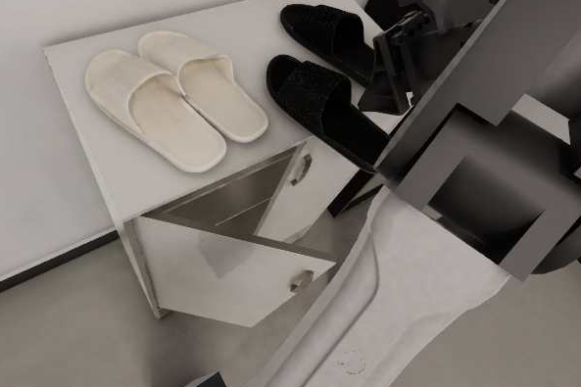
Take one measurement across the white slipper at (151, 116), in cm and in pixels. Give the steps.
Actual size ≈ 10.0 cm
Endpoints: (137, 137), (178, 80)
Size in the image = √((178 - 137)² + (137 - 80)²) = 70 px
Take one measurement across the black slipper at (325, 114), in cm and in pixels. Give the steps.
Actual size ≈ 10.6 cm
Endpoints: (312, 134), (350, 81)
Size in the image = √((350 - 312)² + (134 - 81)²) = 65 px
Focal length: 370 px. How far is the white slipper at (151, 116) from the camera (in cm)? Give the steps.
Distance = focal length · actual size / size in the image = 370 · 10.0 / 70 = 52.9 cm
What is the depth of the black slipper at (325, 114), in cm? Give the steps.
Distance = focal length · actual size / size in the image = 370 · 10.6 / 65 = 60.3 cm
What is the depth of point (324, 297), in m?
0.214
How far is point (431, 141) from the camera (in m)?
0.171
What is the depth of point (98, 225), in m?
1.184
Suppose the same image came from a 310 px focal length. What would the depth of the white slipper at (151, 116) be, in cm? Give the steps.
Distance = focal length · actual size / size in the image = 310 · 10.0 / 70 = 44.3 cm
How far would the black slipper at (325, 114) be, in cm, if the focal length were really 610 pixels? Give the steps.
Distance = focal length · actual size / size in the image = 610 · 10.6 / 65 = 99.5 cm
